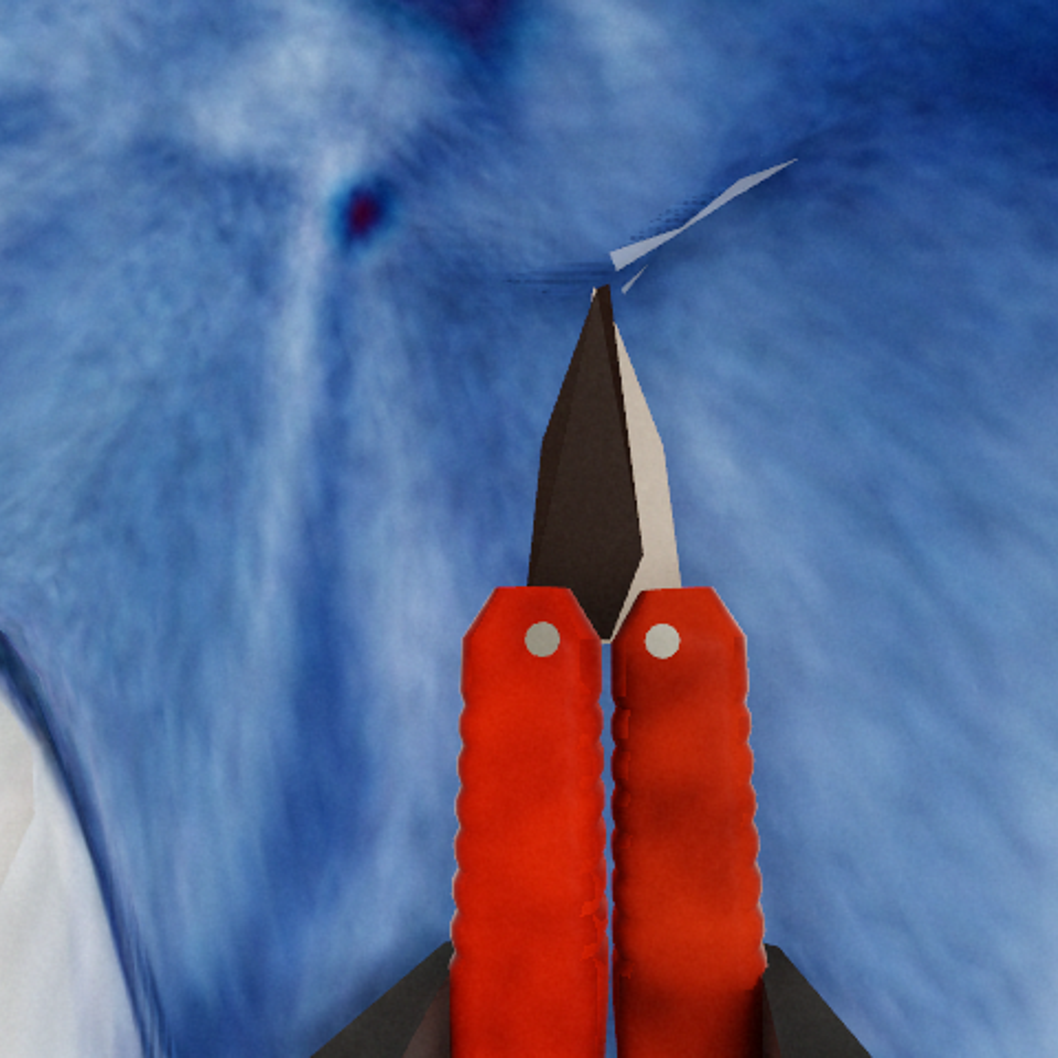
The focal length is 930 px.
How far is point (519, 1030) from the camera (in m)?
0.066
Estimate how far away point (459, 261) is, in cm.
11.7
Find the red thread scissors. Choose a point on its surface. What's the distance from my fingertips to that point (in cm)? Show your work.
Where the fingertips would meet: at (614, 980), depth ≈ 7.8 cm
Red thread scissors: at (587, 490), depth ≈ 7.6 cm
Ahead = object depth − fingertip depth = 7.6 − 7.8 = -0.2 cm
Right of the fingertips ≈ -0.2 cm
Down from the fingertips ≈ -4.1 cm
Distance = √(ahead² + right² + down²) = √((-0.2)² + (-0.2)² + (-4.1)²) = 4.1 cm
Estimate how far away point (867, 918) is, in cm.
6.9
